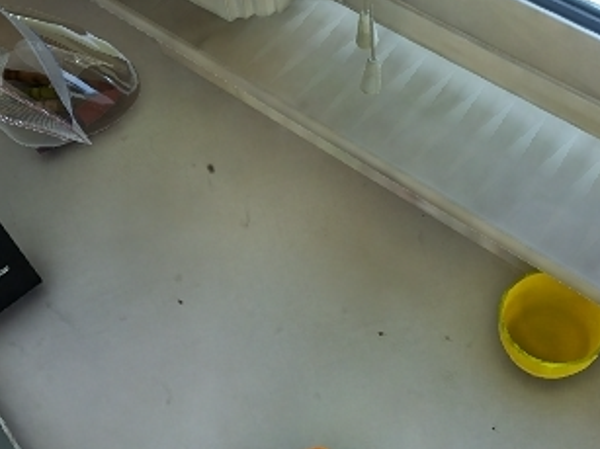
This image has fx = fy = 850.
depth of the spot at (x=2, y=168) (inches): 23
nearer item, the spot at (x=114, y=227) vs the spot at (x=481, y=229): spot at (x=481, y=229)
real distance the spot at (x=481, y=229) to the spot at (x=114, y=227) (inches): 9
which farther the spot at (x=417, y=383) or the spot at (x=67, y=227): spot at (x=67, y=227)
depth to the spot at (x=358, y=6) (inches): 21
